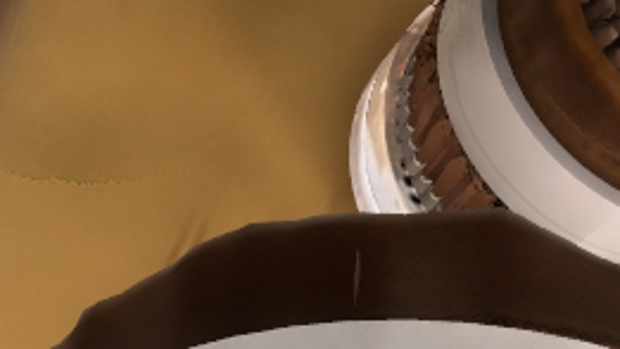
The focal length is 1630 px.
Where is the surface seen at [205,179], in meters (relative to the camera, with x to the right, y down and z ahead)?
(-0.023, 0.001, 0.368)

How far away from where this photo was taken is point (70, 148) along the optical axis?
36.1cm

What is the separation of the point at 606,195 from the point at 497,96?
2.9 centimetres

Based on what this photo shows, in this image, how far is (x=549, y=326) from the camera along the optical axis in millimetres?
110

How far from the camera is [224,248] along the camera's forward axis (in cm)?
12.2

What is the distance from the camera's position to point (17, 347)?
0.341 m

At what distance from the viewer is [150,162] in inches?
14.37

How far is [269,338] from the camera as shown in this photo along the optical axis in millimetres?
99

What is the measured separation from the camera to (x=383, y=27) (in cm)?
39.7

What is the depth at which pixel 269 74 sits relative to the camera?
0.382 meters

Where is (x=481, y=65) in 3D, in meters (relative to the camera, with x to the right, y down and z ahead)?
(0.033, -0.021, 0.317)

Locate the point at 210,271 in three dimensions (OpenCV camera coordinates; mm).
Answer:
(-7, 7, 120)

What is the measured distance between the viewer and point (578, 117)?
0.995 ft

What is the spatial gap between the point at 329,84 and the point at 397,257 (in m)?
0.271
